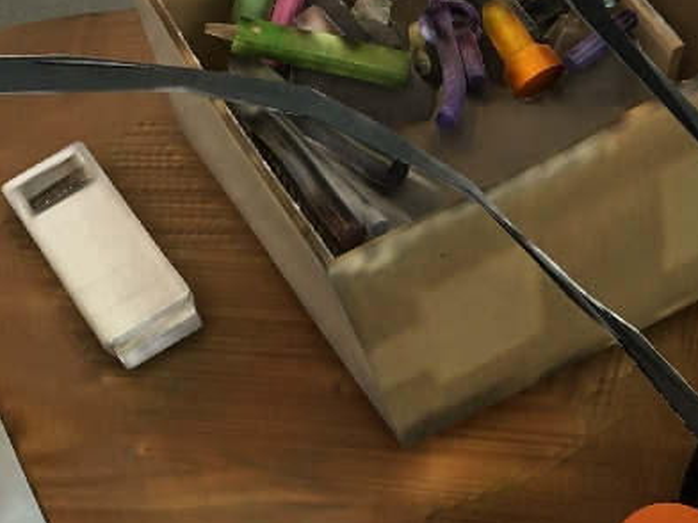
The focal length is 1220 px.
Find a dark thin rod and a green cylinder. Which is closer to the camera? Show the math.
Dark thin rod: at (335, 221), depth ~ 41.8 cm
Green cylinder: at (271, 45), depth ~ 51.4 cm
Depths: 41.8 < 51.4
Closer to the camera: dark thin rod
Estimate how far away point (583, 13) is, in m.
0.192
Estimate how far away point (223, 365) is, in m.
0.516
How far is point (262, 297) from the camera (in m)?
0.535
